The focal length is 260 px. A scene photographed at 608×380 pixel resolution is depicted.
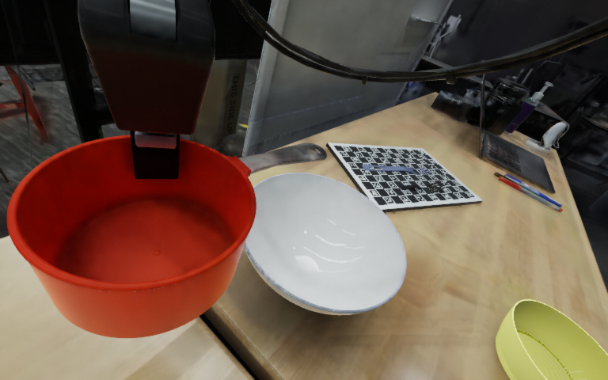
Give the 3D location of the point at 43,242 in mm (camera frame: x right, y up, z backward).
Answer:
(-109, -22, -111)

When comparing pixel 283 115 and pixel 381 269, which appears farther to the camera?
pixel 283 115

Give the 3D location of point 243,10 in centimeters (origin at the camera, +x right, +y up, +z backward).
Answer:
(-4.5, 13.3, -19.6)

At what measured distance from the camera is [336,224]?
339mm

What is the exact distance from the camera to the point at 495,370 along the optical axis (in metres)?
0.288

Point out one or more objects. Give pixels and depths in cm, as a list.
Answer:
- white bowl (335, 245): 33.1 cm
- red measuring cup (118, 272): 12.9 cm
- white curved gadget (541, 146): 110.7 cm
- blue fork (385, 168): 55.2 cm
- dark laptop (526, 160): 88.7 cm

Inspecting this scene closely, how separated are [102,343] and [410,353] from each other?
0.925 ft

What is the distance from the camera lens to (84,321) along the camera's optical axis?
101mm

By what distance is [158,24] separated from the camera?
2.38 inches

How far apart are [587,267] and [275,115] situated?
736mm

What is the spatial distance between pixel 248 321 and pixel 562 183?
108.3 cm

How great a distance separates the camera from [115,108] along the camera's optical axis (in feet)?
0.273

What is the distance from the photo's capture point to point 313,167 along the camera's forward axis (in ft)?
1.607

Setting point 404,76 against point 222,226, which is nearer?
point 222,226

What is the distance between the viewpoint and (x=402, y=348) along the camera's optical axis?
276 millimetres

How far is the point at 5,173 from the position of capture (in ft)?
4.059

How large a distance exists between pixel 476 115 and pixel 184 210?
120.9 centimetres

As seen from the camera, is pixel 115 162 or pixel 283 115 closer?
pixel 115 162
